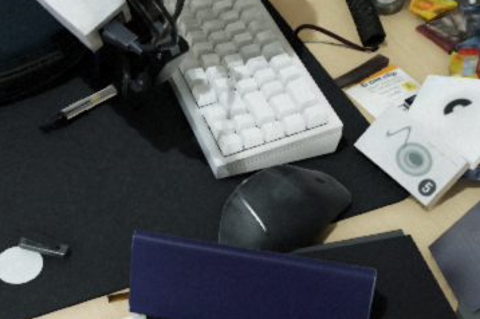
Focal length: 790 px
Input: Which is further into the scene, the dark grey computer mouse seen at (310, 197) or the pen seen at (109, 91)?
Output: pen
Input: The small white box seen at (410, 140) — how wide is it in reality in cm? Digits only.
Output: 4.8
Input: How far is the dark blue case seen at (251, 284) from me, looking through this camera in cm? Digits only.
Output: 53.5
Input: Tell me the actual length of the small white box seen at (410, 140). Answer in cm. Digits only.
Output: 8.8
